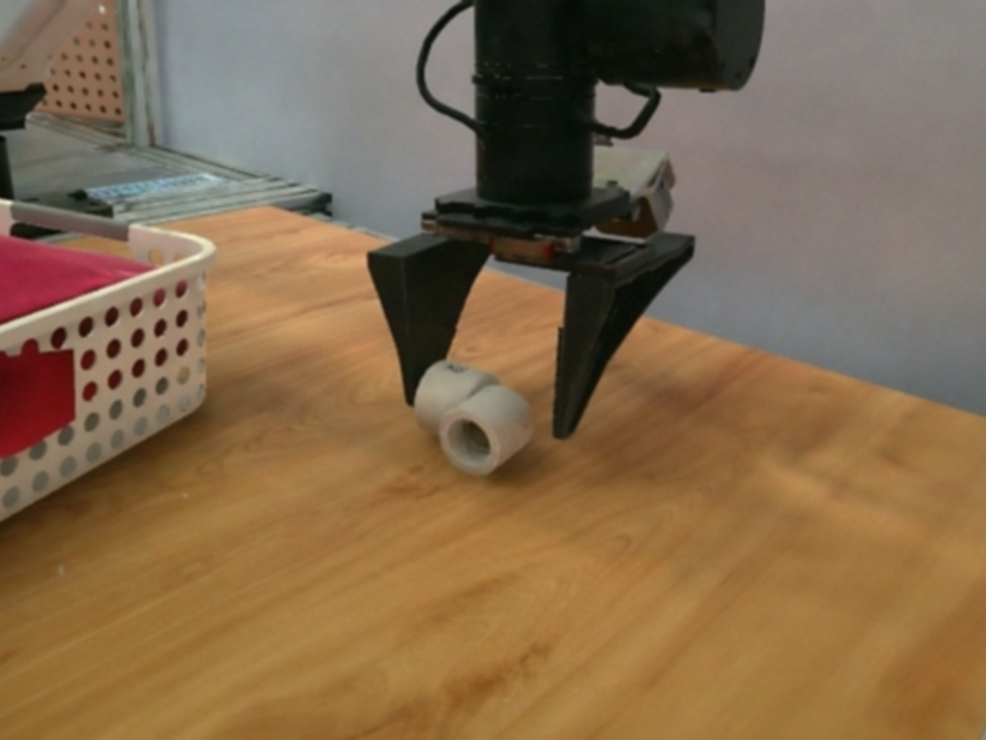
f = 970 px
The real-world width of the white pipe fitting is close to 1.6 in.
